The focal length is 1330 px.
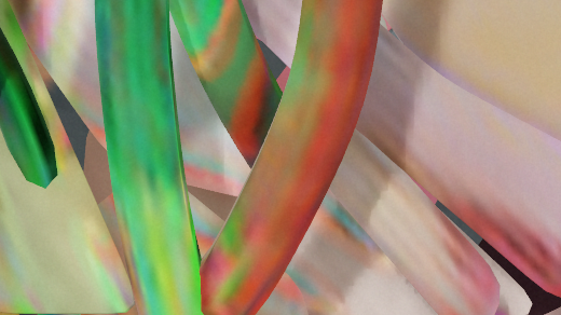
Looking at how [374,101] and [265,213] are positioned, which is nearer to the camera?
[265,213]

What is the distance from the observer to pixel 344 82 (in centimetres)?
13.4

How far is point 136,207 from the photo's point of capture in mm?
146

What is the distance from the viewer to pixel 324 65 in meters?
0.134

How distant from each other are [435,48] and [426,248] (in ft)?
0.092

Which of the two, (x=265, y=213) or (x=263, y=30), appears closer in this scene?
(x=265, y=213)

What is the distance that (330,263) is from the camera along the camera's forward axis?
0.567 feet

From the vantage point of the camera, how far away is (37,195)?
0.167m

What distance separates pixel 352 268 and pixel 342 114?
4.1 cm

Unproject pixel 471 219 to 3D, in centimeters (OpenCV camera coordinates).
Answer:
(2.3, 0.7, 15.8)

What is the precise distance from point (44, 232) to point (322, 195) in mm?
42

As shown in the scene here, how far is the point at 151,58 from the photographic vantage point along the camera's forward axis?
0.482 feet

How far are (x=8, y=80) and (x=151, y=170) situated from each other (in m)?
0.032

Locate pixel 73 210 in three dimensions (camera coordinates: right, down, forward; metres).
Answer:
(-0.026, 0.007, 0.167)

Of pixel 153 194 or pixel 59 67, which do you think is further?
pixel 59 67

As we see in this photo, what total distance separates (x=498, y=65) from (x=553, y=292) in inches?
1.16

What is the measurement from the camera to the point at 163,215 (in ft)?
0.479

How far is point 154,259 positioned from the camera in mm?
146

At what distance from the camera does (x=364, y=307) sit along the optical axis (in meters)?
0.171

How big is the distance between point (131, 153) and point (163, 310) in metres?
0.018

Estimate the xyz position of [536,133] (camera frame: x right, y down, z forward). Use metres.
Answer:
(0.031, -0.003, 0.160)
